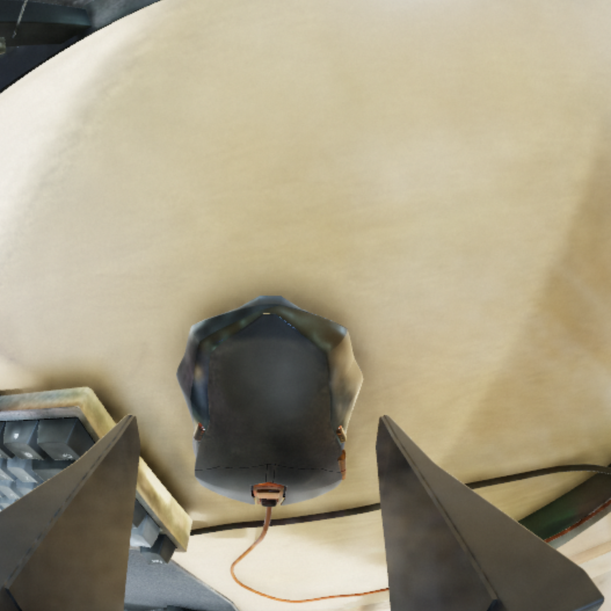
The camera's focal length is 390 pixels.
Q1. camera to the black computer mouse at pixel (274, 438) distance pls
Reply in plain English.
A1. It's 11.9 cm away.

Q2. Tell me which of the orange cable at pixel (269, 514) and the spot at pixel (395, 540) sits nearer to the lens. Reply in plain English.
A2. The spot at pixel (395, 540) is the nearer one.

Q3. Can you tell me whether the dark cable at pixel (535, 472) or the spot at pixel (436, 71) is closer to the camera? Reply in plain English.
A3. The spot at pixel (436, 71), I think.

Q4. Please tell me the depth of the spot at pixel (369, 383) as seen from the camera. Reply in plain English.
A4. That's 15.6 cm.

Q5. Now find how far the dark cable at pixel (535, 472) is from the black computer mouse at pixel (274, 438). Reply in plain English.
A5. approx 19.4 cm

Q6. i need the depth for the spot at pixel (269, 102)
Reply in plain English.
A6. Roughly 9.6 cm.

